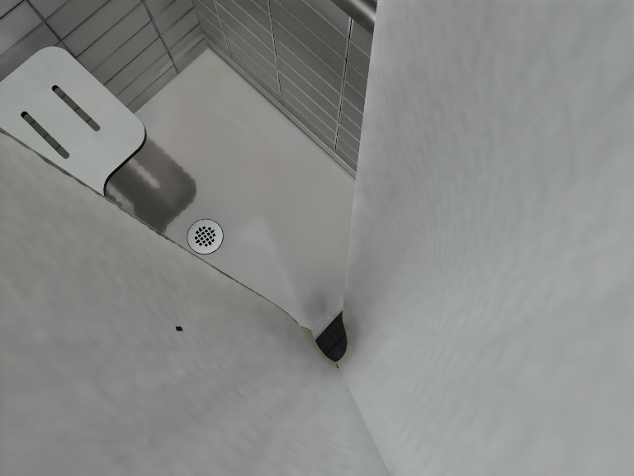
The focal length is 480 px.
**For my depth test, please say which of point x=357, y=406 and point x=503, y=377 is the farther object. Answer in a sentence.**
Point x=357, y=406 sits farther back.

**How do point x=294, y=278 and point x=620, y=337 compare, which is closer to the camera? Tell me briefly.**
Point x=620, y=337, by the look of it.

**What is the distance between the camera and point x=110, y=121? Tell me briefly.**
Depth: 106.2 cm.

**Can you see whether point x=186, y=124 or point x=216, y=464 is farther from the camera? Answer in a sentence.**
That's point x=186, y=124.

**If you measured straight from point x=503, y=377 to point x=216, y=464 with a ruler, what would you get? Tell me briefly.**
Around 4.0 cm.

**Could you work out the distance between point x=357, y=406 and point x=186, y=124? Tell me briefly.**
153.0 cm

